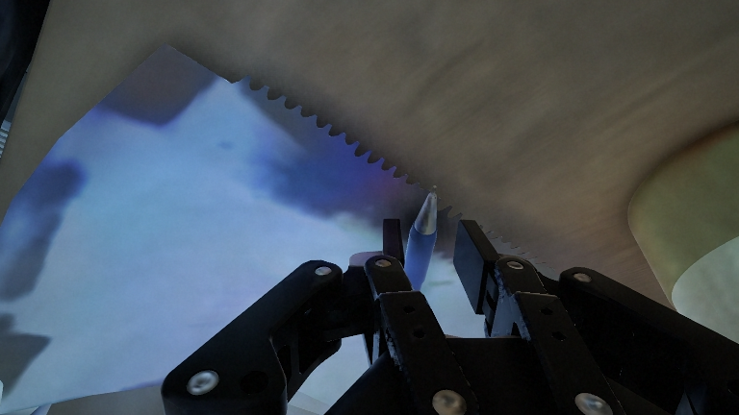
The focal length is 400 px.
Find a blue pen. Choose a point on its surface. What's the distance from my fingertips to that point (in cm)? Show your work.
Where the fingertips would meet: at (424, 240), depth ~ 17.1 cm
Blue pen: at (420, 228), depth ~ 16.2 cm
Forward = object depth - fingertip depth = 16.2 - 17.1 = -0.9 cm
Right of the fingertips ~ -0.3 cm
Down from the fingertips ~ -0.6 cm
Distance = sqrt(forward**2 + right**2 + down**2) = sqrt((-0.9)**2 + (-0.3)**2 + (-0.6)**2) = 1.1 cm
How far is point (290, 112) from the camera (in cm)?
14.0
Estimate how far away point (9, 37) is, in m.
0.139
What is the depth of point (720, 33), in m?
0.133
